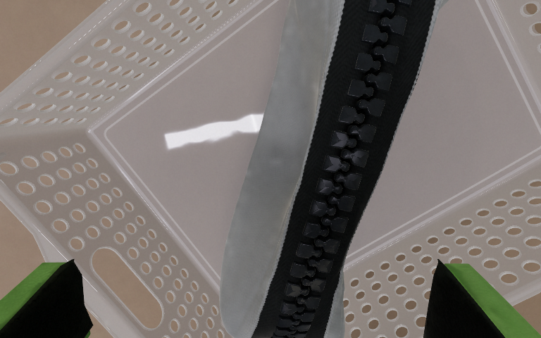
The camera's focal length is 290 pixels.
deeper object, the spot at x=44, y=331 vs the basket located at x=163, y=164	the basket located at x=163, y=164
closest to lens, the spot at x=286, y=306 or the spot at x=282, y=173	the spot at x=286, y=306
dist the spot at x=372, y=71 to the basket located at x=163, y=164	15 centimetres
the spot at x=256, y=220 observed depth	16 centimetres
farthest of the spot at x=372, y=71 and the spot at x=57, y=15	the spot at x=57, y=15
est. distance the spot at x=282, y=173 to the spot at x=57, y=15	17 centimetres
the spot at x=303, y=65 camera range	14 centimetres
